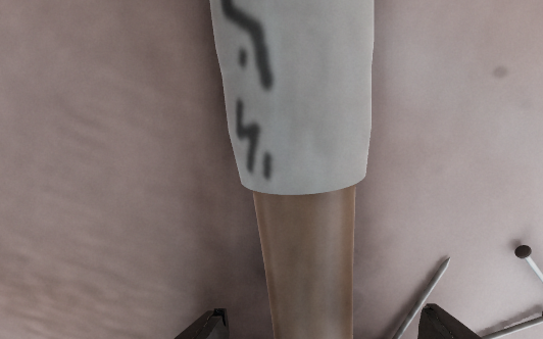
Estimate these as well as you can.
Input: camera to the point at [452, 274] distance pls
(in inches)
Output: The camera is 4.2 in from the point at [452, 274].
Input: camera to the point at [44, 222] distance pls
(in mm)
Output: Depth: 98 mm.
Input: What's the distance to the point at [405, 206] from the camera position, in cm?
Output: 9.8 cm.
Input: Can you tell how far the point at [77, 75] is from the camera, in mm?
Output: Approximately 85 mm.
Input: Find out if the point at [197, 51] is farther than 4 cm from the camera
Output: Yes.
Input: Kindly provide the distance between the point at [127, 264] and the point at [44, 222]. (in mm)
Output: 23 mm
